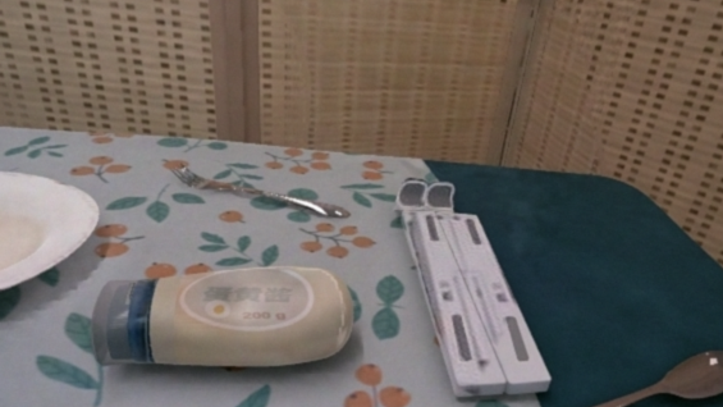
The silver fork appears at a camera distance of twenty inches.
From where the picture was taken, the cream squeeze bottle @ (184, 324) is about twelve inches away.
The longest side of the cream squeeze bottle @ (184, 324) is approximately five inches.
